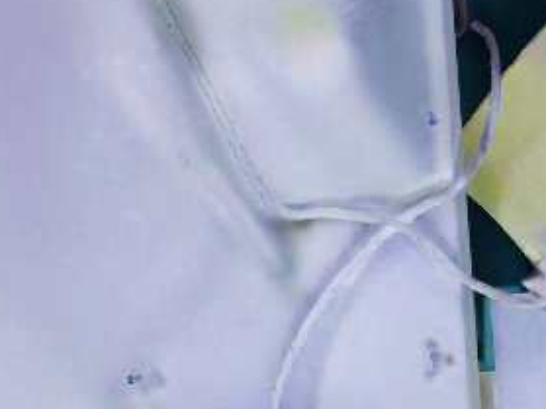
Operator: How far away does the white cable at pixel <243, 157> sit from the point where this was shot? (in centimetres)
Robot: Maybe 35.2 cm.
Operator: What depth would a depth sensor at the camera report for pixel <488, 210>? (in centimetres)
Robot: It's roughly 39.3 cm from the lens.
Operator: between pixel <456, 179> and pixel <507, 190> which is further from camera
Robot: I'd go with pixel <507, 190>.
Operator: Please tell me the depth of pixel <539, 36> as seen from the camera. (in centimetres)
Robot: Somewhere near 37.4 cm.
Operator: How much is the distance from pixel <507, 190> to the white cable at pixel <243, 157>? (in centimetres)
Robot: roughly 9.6 cm
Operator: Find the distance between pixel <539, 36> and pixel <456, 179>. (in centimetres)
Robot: Around 7.1 cm.
